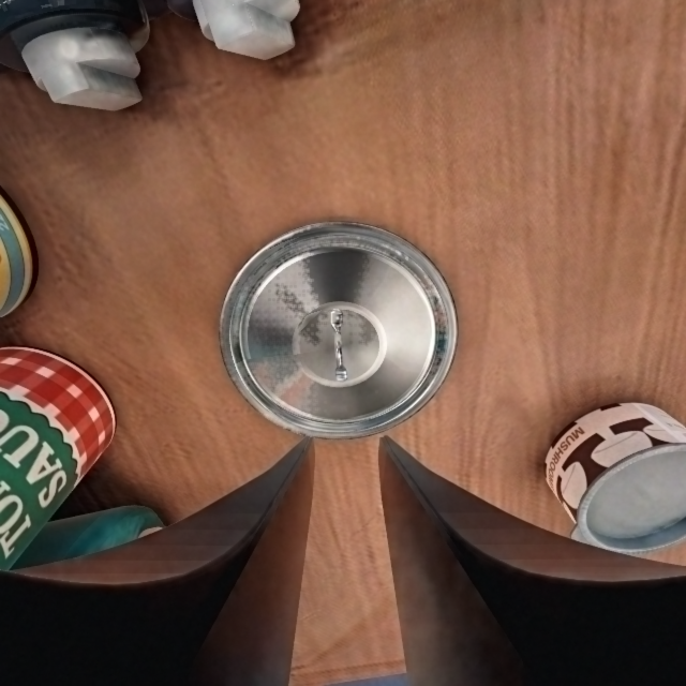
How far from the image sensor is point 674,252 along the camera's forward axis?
5.86 inches

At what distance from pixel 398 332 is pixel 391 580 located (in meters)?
0.17

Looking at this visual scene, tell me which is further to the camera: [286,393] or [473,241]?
[286,393]

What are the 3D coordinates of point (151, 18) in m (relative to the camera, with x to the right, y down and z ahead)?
(-0.058, -0.097, 0.113)

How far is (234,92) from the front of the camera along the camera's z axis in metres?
0.12

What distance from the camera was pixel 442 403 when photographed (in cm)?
17.6

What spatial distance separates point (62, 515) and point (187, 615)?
228mm

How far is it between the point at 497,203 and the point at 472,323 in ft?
0.16

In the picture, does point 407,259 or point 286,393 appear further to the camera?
point 286,393

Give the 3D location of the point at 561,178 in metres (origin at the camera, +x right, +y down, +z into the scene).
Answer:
(0.079, -0.060, 0.136)

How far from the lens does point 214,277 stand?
14.8 cm

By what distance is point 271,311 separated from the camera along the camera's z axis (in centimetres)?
15.2

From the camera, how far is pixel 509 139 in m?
0.13

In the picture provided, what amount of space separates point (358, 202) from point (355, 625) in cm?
26.5

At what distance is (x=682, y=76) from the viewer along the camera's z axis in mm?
124

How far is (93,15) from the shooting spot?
9.1 centimetres

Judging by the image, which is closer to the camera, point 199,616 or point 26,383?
point 199,616
